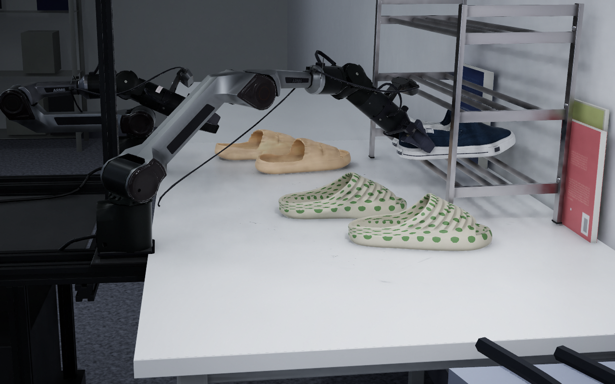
Q1. What's the depth to the spot at (523, 380)?
A1. 1.02 m

Q2. Please determine how far apart the red rectangular slab at (591, 175) and the black cable at (78, 189) are.
A2. 1.13 m

Q3. Distance of the red rectangular slab at (591, 175) from the lens?
A3. 1.55 m

Q4. Okay, the spot at (21, 196) versus the green polka dot slipper at (444, 219): which one's closer to the camera?
A4. the green polka dot slipper at (444, 219)

Q5. The black cable at (78, 189) is how far from the camera?
A5. 2.01 m

